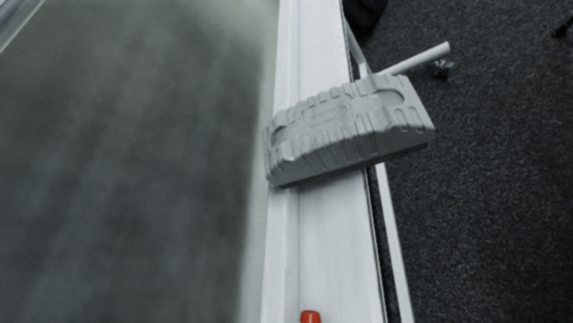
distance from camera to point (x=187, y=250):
43.0 cm
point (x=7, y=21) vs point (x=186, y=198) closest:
point (x=7, y=21)
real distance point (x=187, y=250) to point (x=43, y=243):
20.0 cm
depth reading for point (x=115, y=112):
38.8 cm
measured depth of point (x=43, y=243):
28.4 cm
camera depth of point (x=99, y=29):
39.9 cm
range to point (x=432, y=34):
95.1 cm
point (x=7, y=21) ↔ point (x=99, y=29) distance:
43.6 cm
